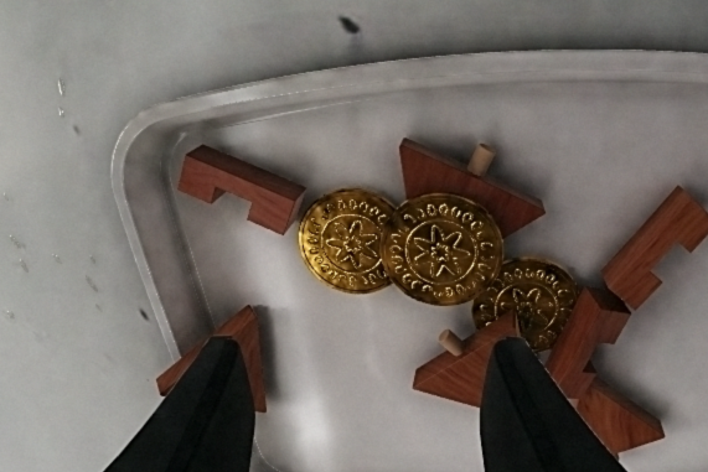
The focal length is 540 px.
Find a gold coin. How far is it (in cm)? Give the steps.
Location: (446, 269)
Endpoints: (379, 248), (503, 248)
Apparent size = 503 − 379 = 124 px
Actual size ≈ 3.4 cm
Depth = focal length × actual size ÷ apparent size = 540 × 3.4 ÷ 124 = 14.8 cm
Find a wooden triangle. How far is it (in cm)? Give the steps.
Location: (492, 195)
Endpoints: (399, 153), (545, 212)
Apparent size = √((545 − 399)² + (212 − 153)²) = 157 px
Actual size ≈ 4.2 cm
Depth = focal length × actual size ÷ apparent size = 540 × 4.2 ÷ 157 = 14.4 cm
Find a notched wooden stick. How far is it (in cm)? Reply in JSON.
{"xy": [629, 270], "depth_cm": 14.0}
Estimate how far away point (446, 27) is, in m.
0.129
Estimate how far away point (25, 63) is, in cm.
15.0
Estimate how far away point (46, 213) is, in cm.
18.3
